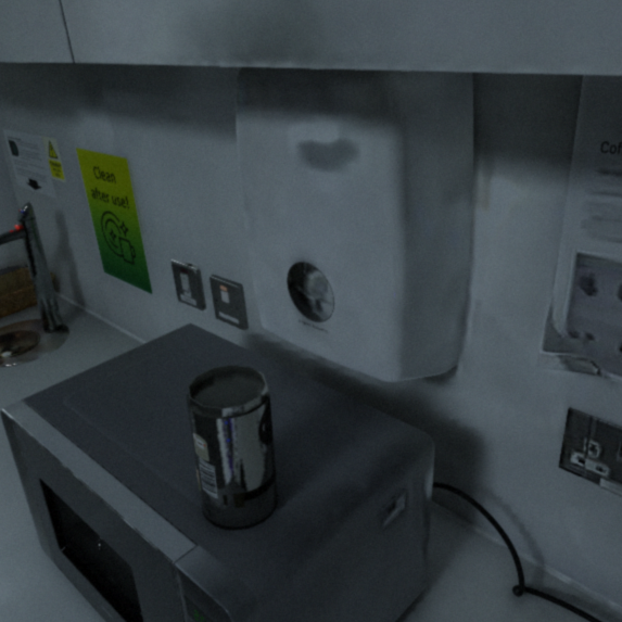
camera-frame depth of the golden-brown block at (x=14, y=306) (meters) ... 1.569
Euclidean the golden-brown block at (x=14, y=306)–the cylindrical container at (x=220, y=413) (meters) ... 1.269
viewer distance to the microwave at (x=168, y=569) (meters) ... 0.542
